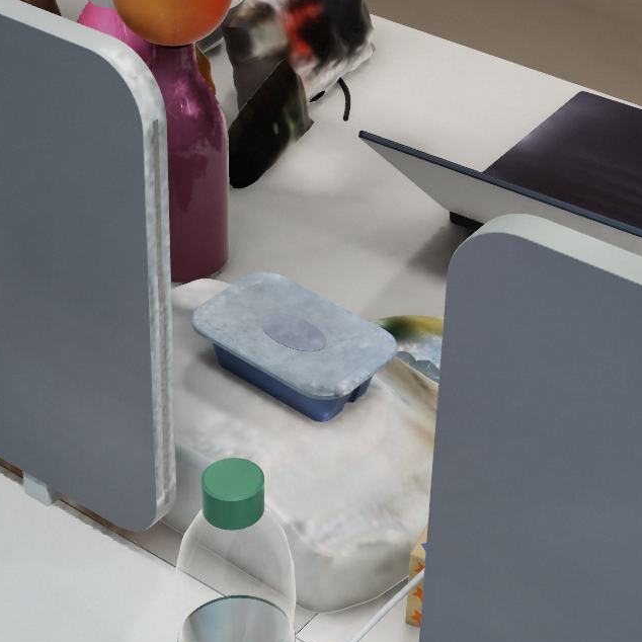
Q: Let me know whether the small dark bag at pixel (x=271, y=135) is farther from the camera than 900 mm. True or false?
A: true
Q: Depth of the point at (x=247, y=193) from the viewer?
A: about 1349 mm
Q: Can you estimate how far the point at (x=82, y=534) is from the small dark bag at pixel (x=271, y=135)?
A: about 466 mm
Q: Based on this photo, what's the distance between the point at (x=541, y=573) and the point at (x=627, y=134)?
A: about 711 mm
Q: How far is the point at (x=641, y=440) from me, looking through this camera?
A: about 692 mm
